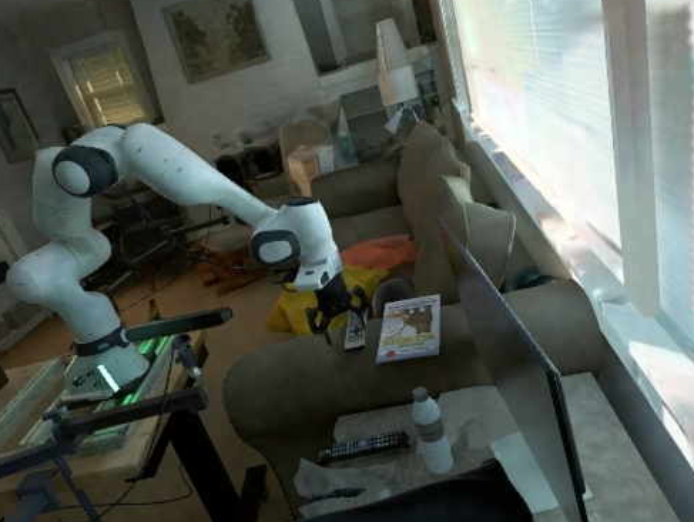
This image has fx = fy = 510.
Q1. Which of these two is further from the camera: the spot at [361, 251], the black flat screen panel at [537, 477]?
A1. The spot at [361, 251].

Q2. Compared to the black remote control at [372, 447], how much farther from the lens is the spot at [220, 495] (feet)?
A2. ~1 foot.

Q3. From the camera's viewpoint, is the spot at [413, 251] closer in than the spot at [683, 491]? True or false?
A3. False.

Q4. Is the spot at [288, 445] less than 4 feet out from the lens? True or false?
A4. False.

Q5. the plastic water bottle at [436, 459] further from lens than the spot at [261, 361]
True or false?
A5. False.

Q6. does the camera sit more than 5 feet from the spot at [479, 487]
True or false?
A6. False.

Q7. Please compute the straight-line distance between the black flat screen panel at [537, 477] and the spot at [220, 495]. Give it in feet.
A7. ~3 feet.

